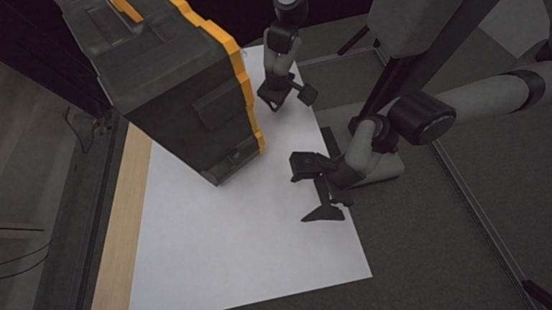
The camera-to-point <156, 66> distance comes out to 8 inches.
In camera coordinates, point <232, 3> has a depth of 54 inches.
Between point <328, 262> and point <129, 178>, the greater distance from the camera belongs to point <129, 178>.
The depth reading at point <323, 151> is 19 inches.
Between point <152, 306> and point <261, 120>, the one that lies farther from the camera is point <261, 120>.
